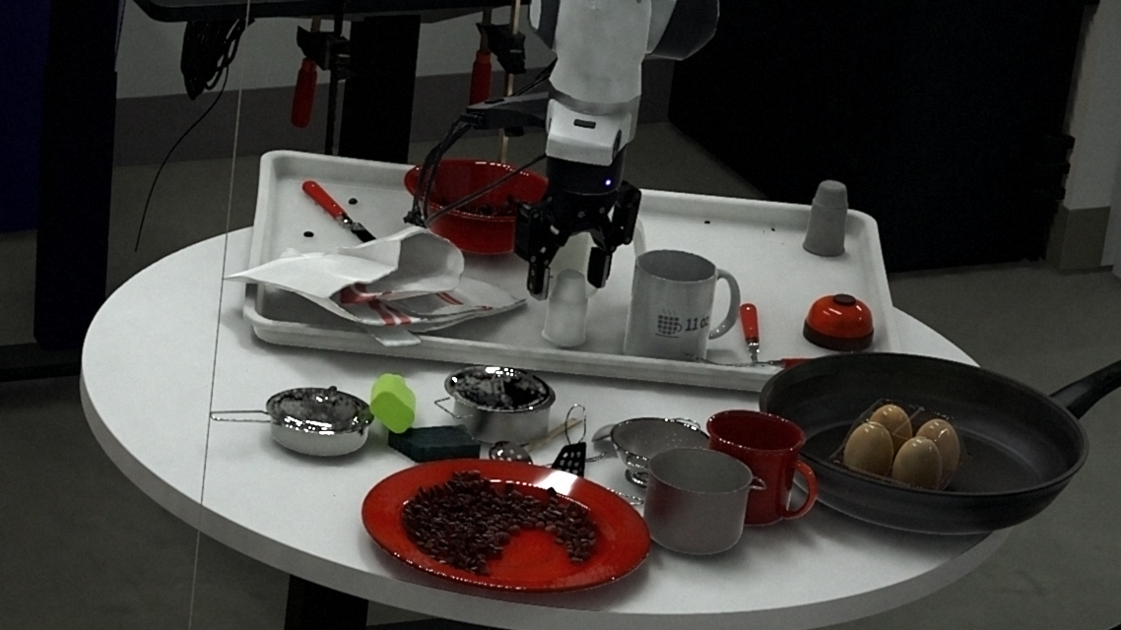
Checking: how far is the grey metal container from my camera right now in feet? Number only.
13.7

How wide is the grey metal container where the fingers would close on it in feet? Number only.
0.3

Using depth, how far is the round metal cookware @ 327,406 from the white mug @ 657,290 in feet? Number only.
1.3

